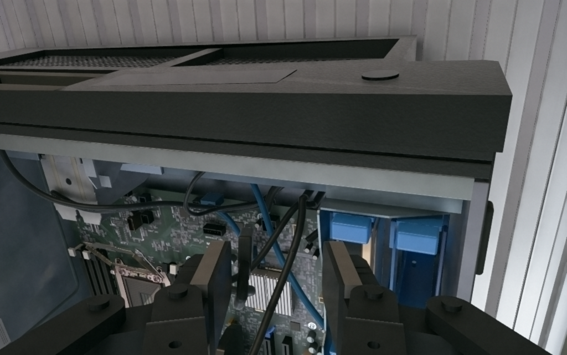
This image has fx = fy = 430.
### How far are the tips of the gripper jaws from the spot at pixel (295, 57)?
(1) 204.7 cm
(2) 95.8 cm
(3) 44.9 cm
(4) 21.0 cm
4

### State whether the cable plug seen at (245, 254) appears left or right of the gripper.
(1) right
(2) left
2

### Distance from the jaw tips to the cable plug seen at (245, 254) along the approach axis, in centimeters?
1.2 cm.

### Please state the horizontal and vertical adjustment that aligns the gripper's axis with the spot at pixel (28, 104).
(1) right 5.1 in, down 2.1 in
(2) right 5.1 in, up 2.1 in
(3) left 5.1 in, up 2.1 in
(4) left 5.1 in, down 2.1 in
3

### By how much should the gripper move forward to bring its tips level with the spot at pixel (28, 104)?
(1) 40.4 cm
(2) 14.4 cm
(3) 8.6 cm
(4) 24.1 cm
3

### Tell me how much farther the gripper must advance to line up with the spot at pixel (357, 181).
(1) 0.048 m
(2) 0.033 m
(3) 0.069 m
2

